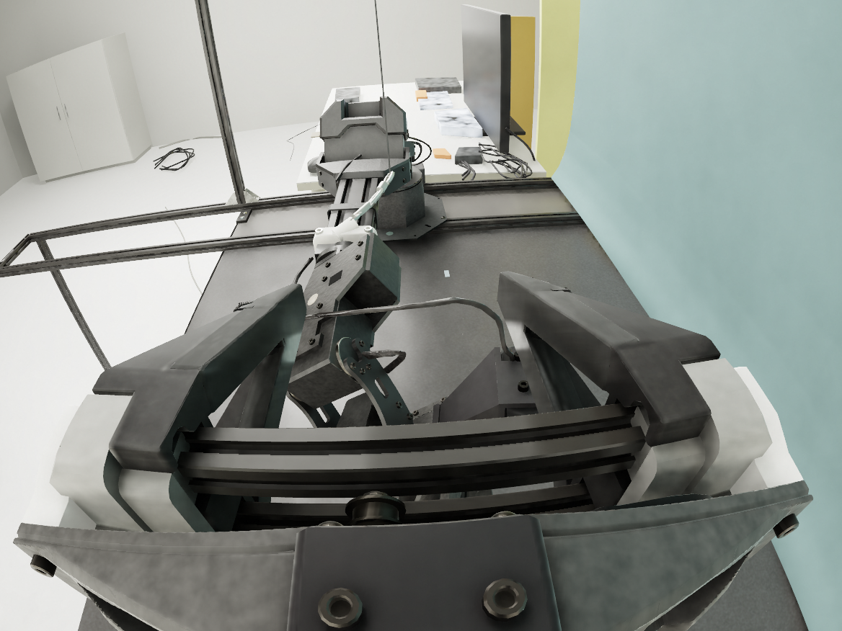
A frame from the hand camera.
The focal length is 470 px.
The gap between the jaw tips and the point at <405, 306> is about 3.8 in.
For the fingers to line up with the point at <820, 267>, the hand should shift 16.0 in to the right.
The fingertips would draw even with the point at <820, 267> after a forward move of 5.0 in.
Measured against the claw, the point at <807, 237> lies right.
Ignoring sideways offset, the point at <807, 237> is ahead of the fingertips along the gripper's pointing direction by 6.2 in.
